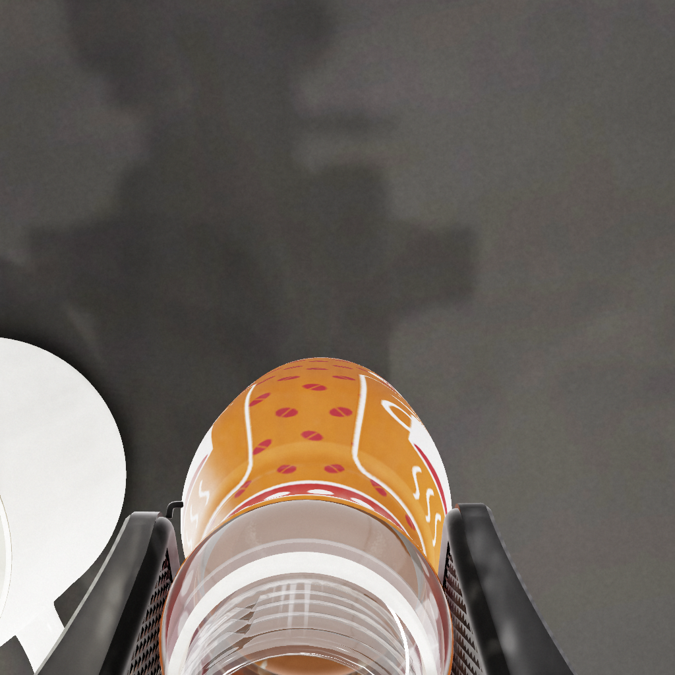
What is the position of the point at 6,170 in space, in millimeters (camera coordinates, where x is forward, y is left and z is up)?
(270, 114, 57)

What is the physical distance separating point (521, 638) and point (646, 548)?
0.709 feet

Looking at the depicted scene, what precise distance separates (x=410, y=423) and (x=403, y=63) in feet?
0.516

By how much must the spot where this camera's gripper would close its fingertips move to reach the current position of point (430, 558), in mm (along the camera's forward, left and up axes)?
(14, -19, -5)

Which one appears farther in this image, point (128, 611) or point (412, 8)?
point (412, 8)

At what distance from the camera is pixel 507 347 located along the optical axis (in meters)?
0.275

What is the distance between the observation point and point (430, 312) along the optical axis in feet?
0.899

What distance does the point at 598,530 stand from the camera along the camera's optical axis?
0.916 ft

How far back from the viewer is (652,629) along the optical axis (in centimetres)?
28.2

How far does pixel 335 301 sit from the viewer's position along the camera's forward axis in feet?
0.898

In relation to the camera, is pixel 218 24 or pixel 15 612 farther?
pixel 218 24

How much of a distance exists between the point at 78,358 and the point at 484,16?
0.183 metres

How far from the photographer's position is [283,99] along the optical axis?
0.269 m

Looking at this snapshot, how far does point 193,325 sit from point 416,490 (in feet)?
0.510

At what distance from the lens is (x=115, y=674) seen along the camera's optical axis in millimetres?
85

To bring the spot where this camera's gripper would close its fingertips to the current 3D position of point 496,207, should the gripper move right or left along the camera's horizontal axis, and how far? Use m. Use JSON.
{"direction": "right", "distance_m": 0.059}

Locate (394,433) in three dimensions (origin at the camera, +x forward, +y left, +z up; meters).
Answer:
(0.147, -0.011, -0.018)

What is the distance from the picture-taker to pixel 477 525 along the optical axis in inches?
4.09

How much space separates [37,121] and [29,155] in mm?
12

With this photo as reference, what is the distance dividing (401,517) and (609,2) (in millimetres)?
220

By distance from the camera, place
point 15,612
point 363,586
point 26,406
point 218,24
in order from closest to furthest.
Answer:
point 363,586, point 15,612, point 26,406, point 218,24

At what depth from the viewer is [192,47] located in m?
0.268

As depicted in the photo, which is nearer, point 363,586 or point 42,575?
point 363,586

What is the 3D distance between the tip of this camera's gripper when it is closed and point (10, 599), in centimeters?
11.1

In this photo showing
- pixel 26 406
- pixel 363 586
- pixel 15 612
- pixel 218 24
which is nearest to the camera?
pixel 363 586

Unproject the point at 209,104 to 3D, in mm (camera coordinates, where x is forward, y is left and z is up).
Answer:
(269, 44, 80)

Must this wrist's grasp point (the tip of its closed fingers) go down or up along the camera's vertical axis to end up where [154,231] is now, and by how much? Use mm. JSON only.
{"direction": "up", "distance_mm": 68}
